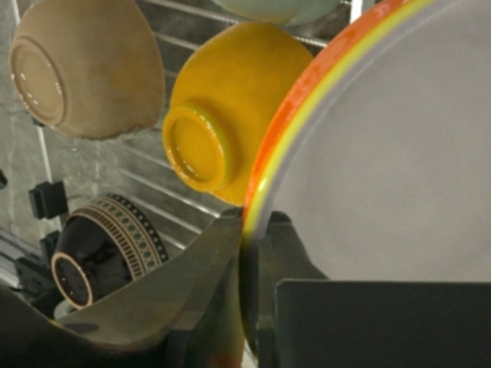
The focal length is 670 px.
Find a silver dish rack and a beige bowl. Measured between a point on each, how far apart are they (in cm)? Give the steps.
Silver dish rack: at (49, 203), depth ≈ 57.2 cm
Beige bowl: at (91, 33), depth ≈ 42.2 cm
Difference across the image ≈ 12.4 cm
Depth difference = 57.2 - 42.2 = 15.0 cm
Distance = √(difference across the image² + depth difference²) = √(12.4² + 15.0²) = 19.5 cm
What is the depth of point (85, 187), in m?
0.675
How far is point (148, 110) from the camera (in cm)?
46.1
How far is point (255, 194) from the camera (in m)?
0.116
